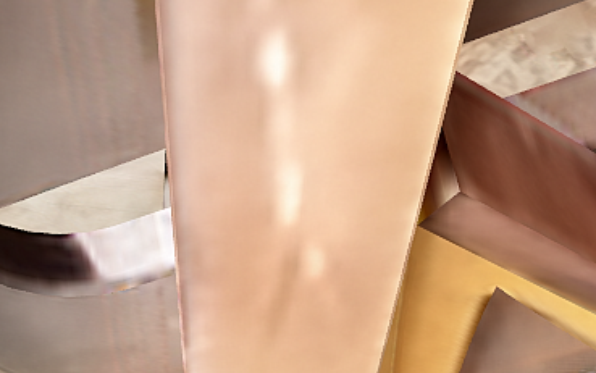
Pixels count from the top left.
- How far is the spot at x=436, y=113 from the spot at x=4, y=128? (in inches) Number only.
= 3.5
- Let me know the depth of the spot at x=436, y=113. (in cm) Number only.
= 17.3
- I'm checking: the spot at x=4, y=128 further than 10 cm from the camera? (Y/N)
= Y.
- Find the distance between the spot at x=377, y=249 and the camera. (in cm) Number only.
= 20.7
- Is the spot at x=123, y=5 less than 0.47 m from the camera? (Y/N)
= Y.
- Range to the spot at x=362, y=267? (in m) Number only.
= 0.212
